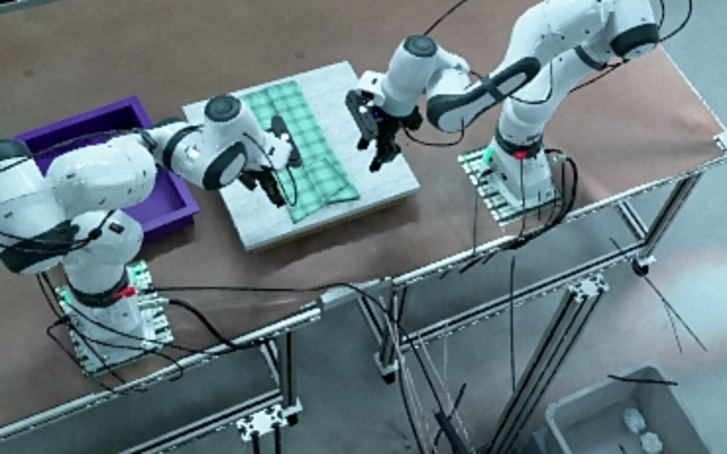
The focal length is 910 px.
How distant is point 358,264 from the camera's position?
2.23 meters

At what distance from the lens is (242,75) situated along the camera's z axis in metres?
2.53

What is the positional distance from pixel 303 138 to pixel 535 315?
1141 millimetres

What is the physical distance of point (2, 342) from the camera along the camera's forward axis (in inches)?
82.24

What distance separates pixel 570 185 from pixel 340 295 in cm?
69.6

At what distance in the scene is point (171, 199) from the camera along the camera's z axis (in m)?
2.30

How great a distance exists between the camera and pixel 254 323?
2.14 metres

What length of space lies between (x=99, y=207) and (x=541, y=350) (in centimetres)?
104.8

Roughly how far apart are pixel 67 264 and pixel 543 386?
1.14 metres

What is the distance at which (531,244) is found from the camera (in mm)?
3171

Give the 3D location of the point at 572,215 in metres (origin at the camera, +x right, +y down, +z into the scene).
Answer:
(0.551, -0.031, 2.353)

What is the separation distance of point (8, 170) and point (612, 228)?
2269mm

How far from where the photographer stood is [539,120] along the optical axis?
6.759ft

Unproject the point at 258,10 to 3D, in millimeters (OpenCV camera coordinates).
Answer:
(-294, -619, 2655)

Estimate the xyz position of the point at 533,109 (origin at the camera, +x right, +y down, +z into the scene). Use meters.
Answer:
(0.386, -0.267, 2.032)

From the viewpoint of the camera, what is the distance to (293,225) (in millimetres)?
2188

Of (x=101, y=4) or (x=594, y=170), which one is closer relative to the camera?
(x=594, y=170)

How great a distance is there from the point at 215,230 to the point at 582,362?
1.34m

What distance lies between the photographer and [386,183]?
89.19 inches
